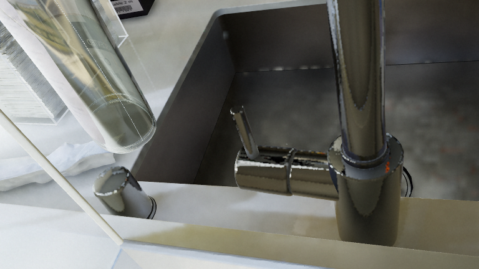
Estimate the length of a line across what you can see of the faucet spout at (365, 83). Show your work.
Actual size ≈ 2.8 cm
Edges: (335, 84), (385, 83)
Apparent size = √((385 − 335)² + (84 − 83)²) = 50 px
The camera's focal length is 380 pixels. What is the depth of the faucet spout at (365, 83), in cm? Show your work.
Depth = focal length × actual size / apparent size = 380 × 2.8 / 50 = 21.3 cm
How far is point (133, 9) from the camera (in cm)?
77.7
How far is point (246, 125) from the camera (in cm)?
28.5
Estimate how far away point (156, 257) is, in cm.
27.2
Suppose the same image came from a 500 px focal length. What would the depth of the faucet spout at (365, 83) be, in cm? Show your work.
Depth = focal length × actual size / apparent size = 500 × 2.8 / 50 = 28.0 cm
